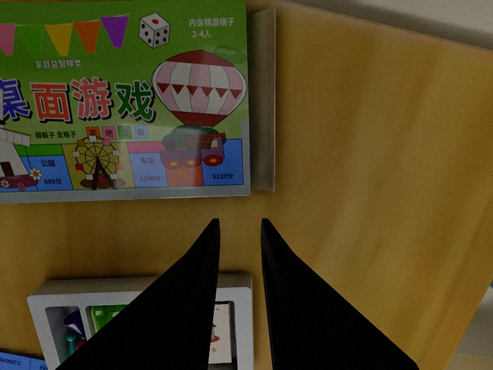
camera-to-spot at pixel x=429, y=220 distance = 18.3 centimeters
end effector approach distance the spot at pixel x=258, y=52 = 8.7 centimeters
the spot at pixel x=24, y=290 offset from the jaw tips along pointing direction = 2.7 centimeters
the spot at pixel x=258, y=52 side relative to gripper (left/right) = right
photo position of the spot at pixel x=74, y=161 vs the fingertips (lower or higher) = higher
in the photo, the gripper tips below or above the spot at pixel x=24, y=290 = above
